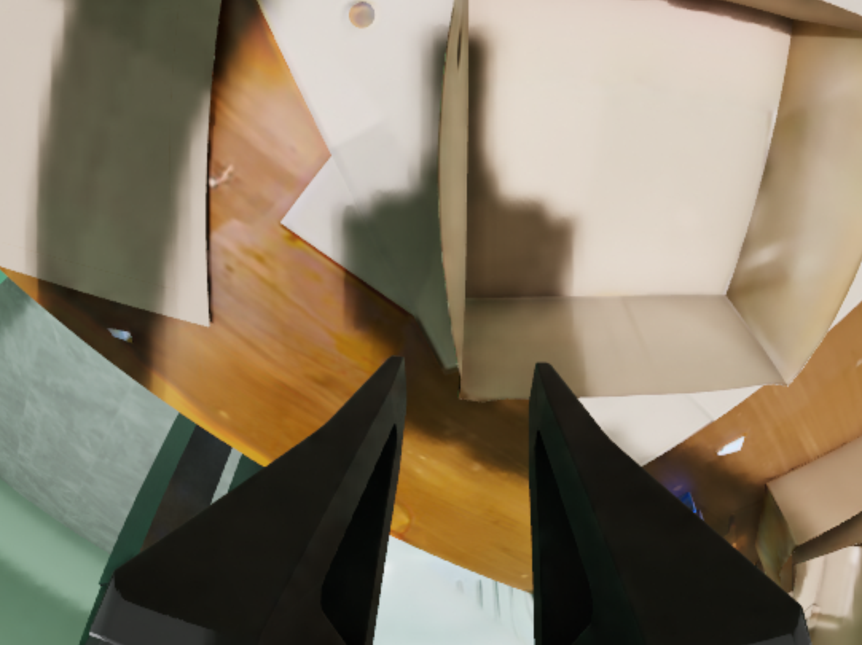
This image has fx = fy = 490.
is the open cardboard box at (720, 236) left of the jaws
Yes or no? No
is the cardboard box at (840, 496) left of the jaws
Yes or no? No
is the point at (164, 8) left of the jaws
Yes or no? Yes
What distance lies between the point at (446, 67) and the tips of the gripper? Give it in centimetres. That's about 8.2 centimetres.
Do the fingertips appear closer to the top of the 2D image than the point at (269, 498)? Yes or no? Yes.
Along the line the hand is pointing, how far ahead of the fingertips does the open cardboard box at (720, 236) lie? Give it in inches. The open cardboard box at (720, 236) is 4.9 inches ahead.
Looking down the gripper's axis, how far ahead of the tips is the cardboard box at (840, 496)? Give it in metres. 0.084 metres ahead.
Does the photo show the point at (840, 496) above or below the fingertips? In the photo, the point at (840, 496) is below the fingertips.
